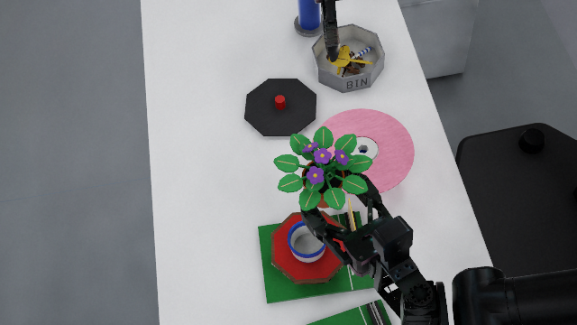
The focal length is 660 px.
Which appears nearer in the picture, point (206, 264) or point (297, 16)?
point (206, 264)

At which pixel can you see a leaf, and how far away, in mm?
(343, 55), 1388 mm

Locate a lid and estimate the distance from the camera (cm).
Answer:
(288, 113), 137.4 cm

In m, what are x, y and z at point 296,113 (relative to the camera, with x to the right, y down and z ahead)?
(0.016, -0.103, 1.373)

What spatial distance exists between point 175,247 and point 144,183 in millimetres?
1061

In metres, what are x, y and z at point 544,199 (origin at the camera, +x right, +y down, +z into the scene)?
(0.681, 0.097, 1.746)

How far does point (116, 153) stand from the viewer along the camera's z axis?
233.3 centimetres

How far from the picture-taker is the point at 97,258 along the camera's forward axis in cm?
212.0

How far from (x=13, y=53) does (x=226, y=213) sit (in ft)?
5.787

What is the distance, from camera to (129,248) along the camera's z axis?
2.130m

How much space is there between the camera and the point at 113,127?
7.860 feet

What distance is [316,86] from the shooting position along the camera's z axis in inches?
55.93

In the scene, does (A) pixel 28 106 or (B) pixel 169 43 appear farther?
(A) pixel 28 106

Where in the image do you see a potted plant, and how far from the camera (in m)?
(324, 190), 1.020 m

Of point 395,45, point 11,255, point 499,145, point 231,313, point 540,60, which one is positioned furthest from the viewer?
point 540,60

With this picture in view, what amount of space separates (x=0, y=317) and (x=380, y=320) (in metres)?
1.415

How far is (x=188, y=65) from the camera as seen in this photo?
1478 millimetres

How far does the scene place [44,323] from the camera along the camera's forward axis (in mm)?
2018

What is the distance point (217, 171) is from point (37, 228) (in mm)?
1138

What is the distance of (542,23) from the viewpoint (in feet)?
8.161
